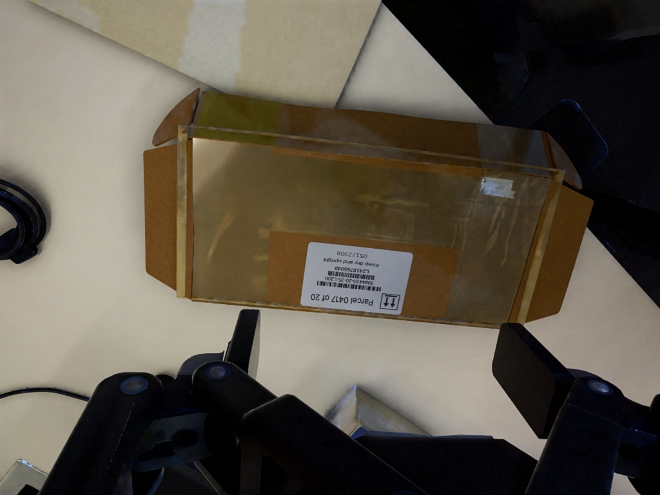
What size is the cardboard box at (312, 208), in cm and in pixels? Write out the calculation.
Physical span ≈ 31.5 cm
Opposite edges: (144, 188), (581, 242)
Span in pixels = √((581 − 144)² + (242 − 188)²) = 440 px
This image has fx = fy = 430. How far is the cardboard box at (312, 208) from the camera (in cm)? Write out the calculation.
Distance from the camera = focal length × physical span / span in pixels = 430 × 31.5 / 440 = 30.8 cm
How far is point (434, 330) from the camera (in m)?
0.384
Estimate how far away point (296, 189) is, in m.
0.293
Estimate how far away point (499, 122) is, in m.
1.060
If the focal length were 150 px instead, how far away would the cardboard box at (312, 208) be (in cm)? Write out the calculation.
Distance from the camera = focal length × physical span / span in pixels = 150 × 31.5 / 440 = 10.7 cm
